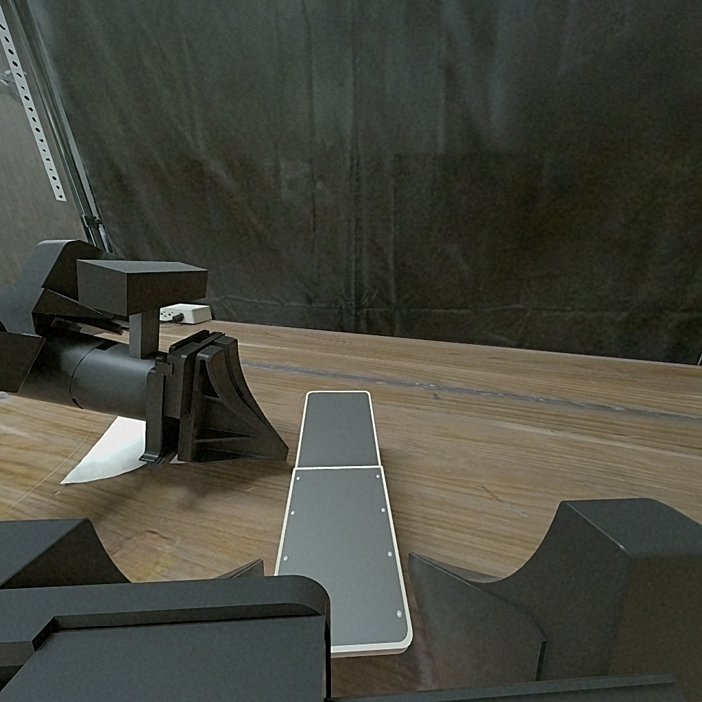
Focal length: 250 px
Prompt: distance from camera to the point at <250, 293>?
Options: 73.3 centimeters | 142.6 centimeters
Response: 73.3 centimeters

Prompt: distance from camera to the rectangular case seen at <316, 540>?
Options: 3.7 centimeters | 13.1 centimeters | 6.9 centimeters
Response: 13.1 centimeters

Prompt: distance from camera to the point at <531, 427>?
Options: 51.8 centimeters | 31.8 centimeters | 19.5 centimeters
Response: 31.8 centimeters

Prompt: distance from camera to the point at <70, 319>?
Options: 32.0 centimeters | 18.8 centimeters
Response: 18.8 centimeters

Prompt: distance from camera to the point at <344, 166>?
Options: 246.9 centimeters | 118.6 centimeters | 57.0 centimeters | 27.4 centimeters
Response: 57.0 centimeters

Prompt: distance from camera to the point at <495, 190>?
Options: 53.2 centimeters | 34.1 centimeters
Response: 53.2 centimeters

